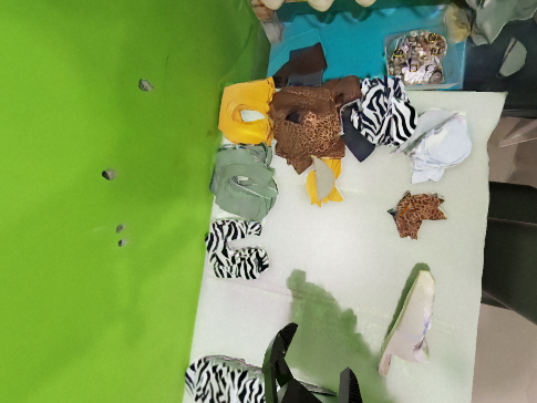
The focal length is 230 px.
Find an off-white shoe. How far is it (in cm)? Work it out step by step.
Position in the image: (417, 322)
Edge pixels: (404, 360), (430, 272)
Size in pixels = √((430 − 404)² + (360 − 272)²) = 92 px
Actual size ≈ 17.5 cm
Depth = focal length × actual size / size in pixels = 230 × 17.5 / 92 = 43.8 cm
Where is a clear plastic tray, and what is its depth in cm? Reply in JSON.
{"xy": [450, 70], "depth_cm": 60.1}
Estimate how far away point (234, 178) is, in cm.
58.8
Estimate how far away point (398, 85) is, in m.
0.482
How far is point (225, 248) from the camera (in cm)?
58.7
